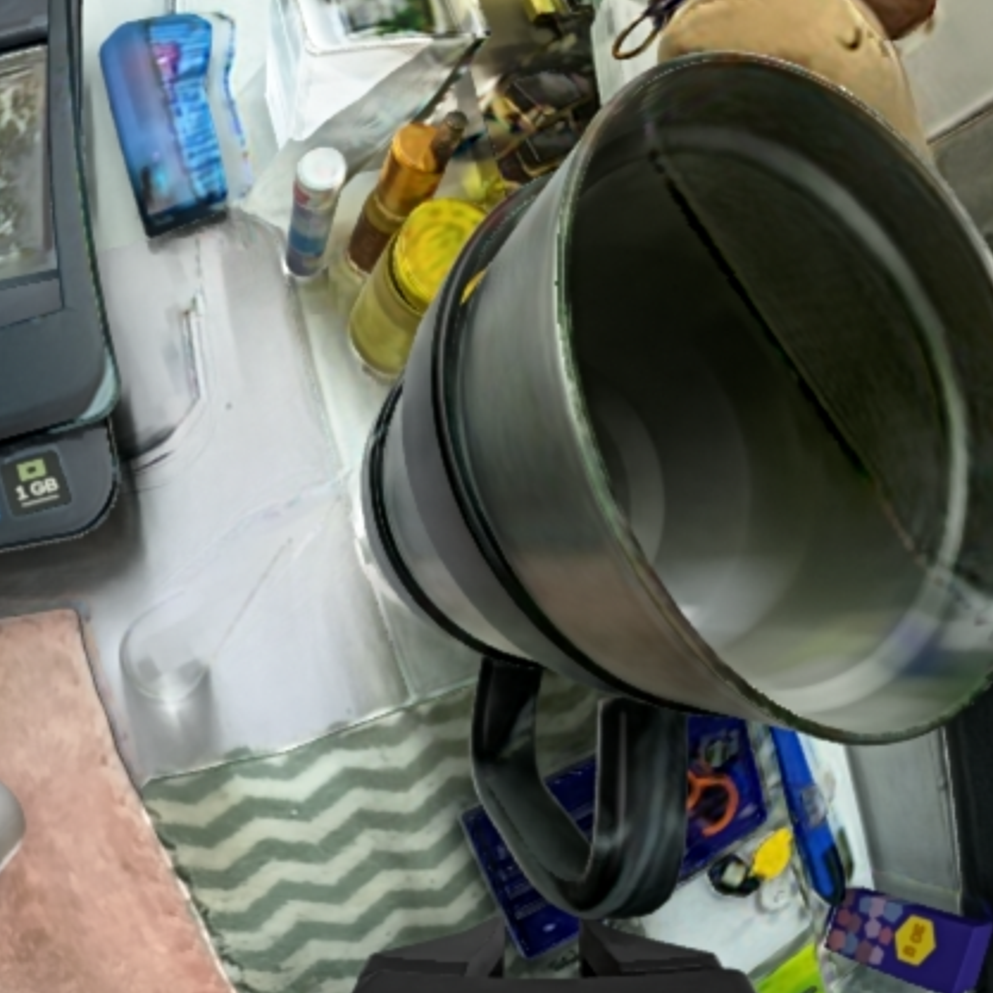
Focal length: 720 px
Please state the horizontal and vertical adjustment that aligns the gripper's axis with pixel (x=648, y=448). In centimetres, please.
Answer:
The sideways and vertical offset from the gripper's axis to pixel (x=648, y=448) is 3.2 centimetres to the right and 14.2 centimetres up.
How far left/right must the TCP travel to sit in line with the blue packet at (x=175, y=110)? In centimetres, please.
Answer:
I'd say 14.2 centimetres to the left.
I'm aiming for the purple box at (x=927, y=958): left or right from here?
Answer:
Right, as far as I can tell.
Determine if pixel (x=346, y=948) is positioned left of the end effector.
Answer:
Yes
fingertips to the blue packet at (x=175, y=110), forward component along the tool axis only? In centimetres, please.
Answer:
Still 2.0 centimetres.
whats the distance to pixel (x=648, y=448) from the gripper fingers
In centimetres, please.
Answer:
approx 14.7 centimetres
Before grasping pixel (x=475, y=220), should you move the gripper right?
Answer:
No
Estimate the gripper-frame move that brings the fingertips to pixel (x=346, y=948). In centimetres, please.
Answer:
Move 7.0 centimetres to the left, 3.6 centimetres down and 4.3 centimetres forward.
